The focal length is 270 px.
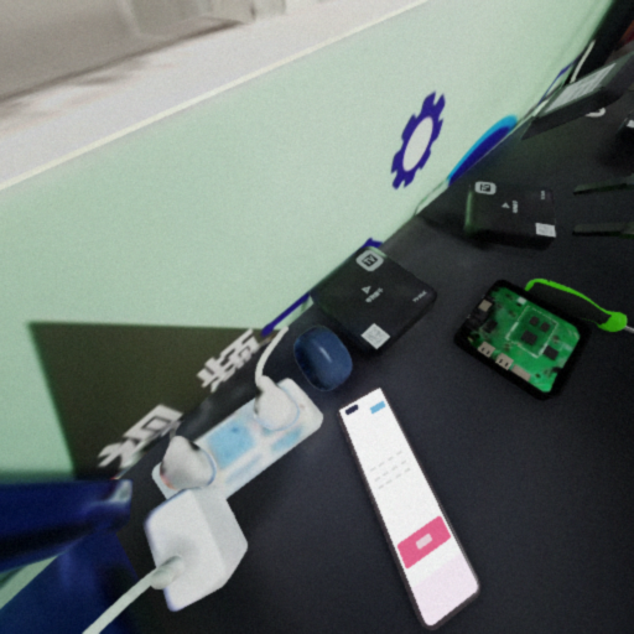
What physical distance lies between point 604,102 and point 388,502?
50.3 cm

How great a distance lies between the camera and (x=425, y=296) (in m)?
0.309

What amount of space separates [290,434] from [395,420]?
107mm

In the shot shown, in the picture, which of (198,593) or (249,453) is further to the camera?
(249,453)

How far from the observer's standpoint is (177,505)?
0.164m

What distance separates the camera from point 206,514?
16.6cm

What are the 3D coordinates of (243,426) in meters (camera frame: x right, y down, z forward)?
(-0.069, 0.102, 0.252)

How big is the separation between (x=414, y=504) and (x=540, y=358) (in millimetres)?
206

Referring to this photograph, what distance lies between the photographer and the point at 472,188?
40.0 cm

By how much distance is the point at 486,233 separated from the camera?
363 mm

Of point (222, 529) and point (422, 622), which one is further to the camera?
point (422, 622)

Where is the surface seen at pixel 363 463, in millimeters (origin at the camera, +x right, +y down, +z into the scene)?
(44, 139, 257)

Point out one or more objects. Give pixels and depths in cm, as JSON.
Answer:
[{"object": "green circuit board", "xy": [533, 339], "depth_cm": 30.5}, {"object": "smartphone", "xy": [403, 493], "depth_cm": 24.4}, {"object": "black box", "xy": [536, 224], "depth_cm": 35.7}, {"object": "white charger plug", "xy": [214, 549], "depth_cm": 15.3}]

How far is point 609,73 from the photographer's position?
13.10 inches

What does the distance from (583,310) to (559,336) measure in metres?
0.043

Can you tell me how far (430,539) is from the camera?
227 mm

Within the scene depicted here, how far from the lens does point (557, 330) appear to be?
310 mm

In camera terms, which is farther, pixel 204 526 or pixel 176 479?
pixel 176 479
